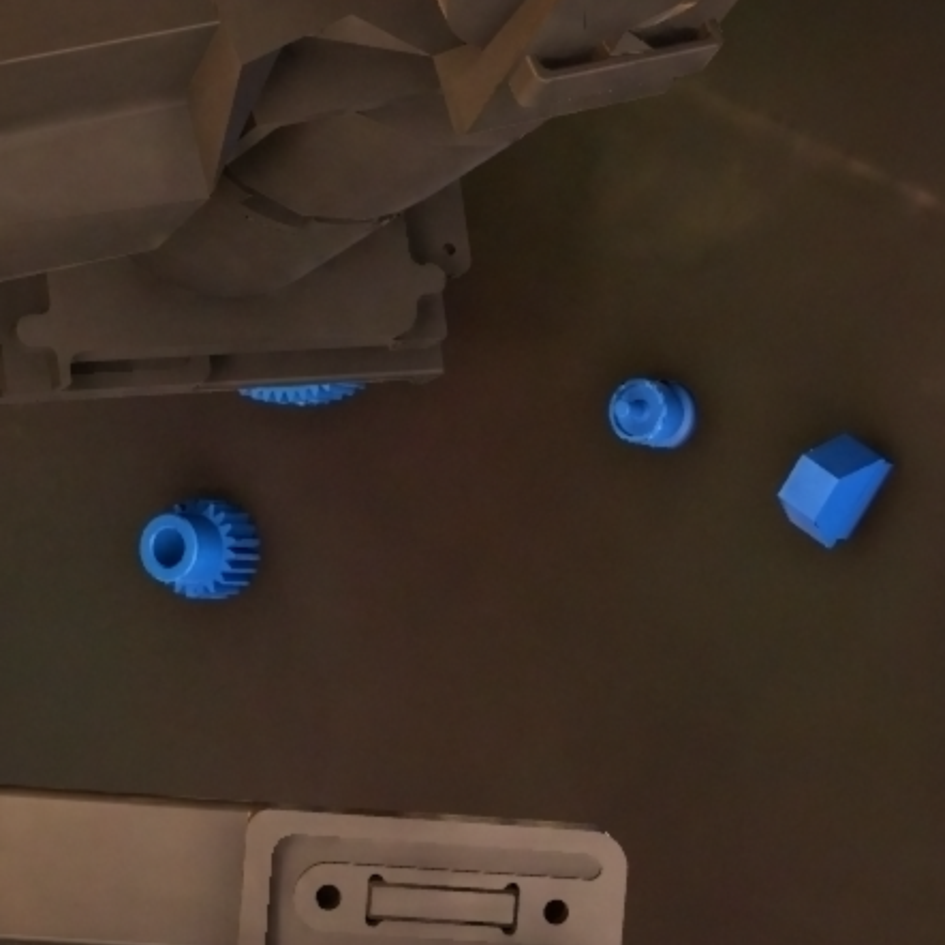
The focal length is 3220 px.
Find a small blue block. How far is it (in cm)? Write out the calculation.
Position in the image: (834, 486)
Edge pixels: (803, 531), (859, 441)
Size in pixels = sqrt((859 - 803)**2 + (531 - 441)**2) = 106 px
Actual size ~ 2.1 cm
Distance = focal length * actual size / size in pixels = 3220 * 2.1 / 106 = 63.8 cm
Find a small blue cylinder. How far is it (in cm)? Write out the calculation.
Position in the image: (640, 400)
Edge pixels: (651, 446), (656, 380)
Size in pixels = sqrt((656 - 651)**2 + (446 - 380)**2) = 66 px
Actual size ~ 1.4 cm
Distance = focal length * actual size / size in pixels = 3220 * 1.4 / 66 = 68.3 cm
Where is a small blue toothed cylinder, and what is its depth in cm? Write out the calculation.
Position in the image: (193, 561)
Edge pixels: (141, 549), (254, 549)
Size in pixels = 254 - 141 = 113 px
Actual size ~ 2.6 cm
Distance = focal length * actual size / size in pixels = 3220 * 2.6 / 113 = 74.1 cm
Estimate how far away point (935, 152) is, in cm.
64.8
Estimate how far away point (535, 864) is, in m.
0.426
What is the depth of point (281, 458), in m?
0.715
